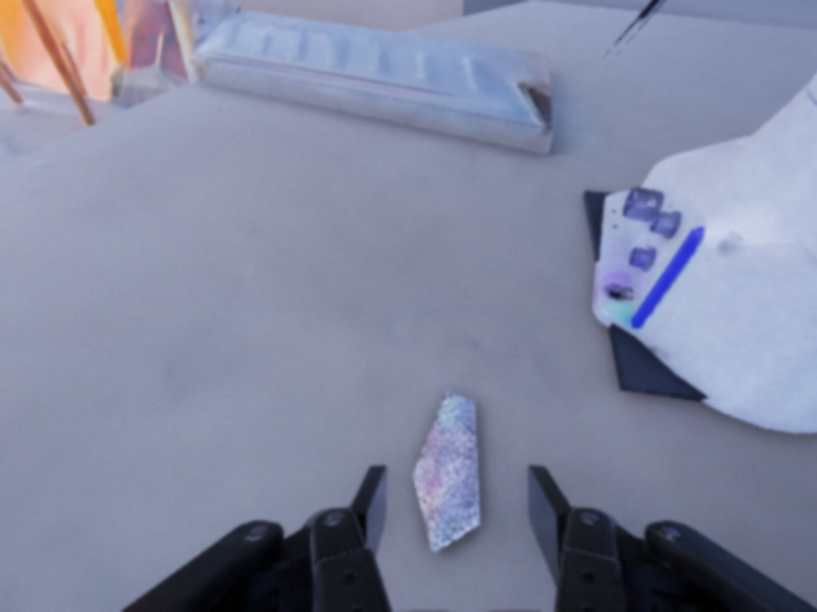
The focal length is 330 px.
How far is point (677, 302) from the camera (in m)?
0.190
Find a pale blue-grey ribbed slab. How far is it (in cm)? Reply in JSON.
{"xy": [376, 70], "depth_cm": 46.5}
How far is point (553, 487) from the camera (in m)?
0.115
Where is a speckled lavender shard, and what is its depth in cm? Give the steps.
Position in the image: (439, 485)
Edges: (413, 473), (477, 470)
Apparent size = √((477 - 413)² + (473 - 470)²) = 64 px
True size ≈ 3.3 cm
Distance from the camera = focal length × true size / apparent size = 330 × 3.3 / 64 = 17.0 cm
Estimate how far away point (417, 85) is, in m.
0.433
